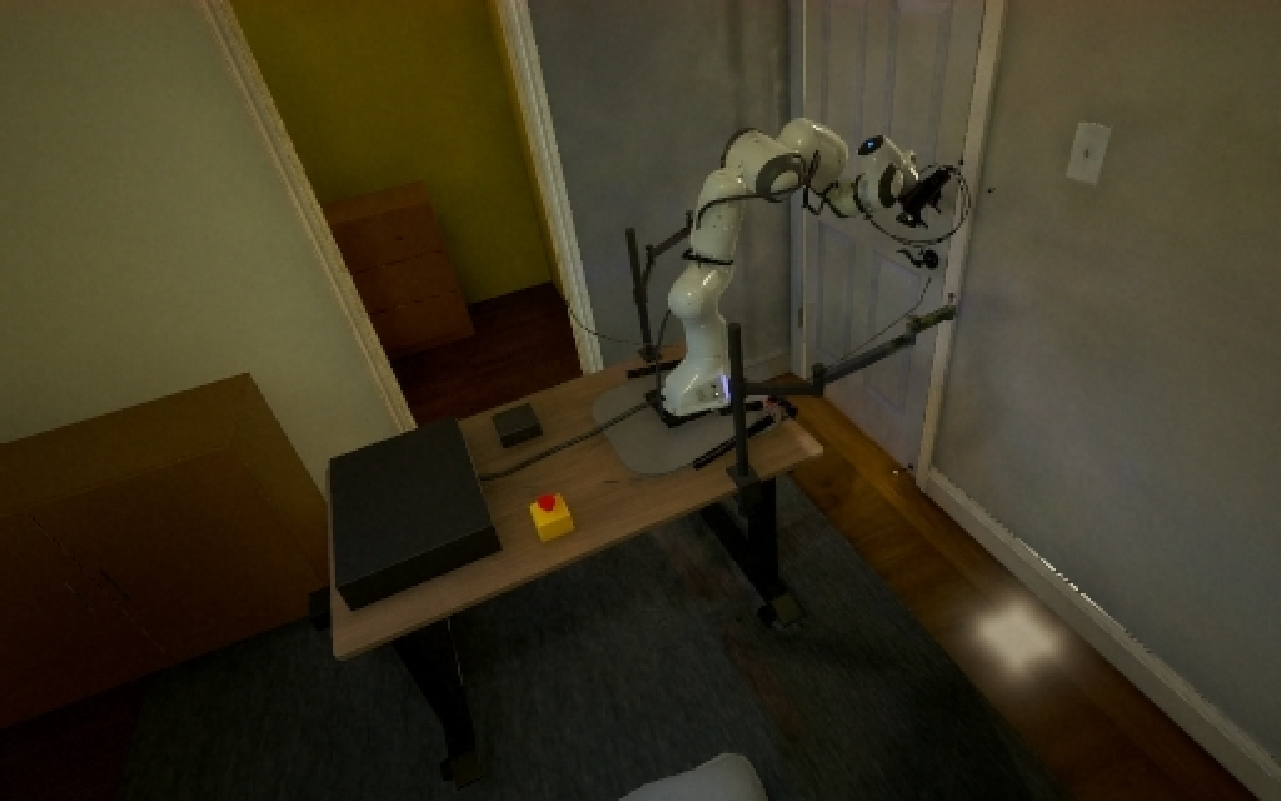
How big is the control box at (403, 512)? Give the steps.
Actual size: about 34.8 cm
Opposite edges: (333, 537), (479, 485)
Size in the image = sqrt((479 - 333)^2 + (537 - 485)^2) = 155 px
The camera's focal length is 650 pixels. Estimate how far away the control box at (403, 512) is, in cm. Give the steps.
Depth = focal length * actual size / size in the image = 650 * 34.8 / 155 = 145.9 cm
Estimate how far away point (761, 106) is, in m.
2.472
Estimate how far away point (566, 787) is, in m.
1.806
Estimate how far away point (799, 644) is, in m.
2.051
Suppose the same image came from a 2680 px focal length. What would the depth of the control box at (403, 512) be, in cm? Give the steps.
Depth = focal length * actual size / size in the image = 2680 * 34.8 / 155 = 601.7 cm
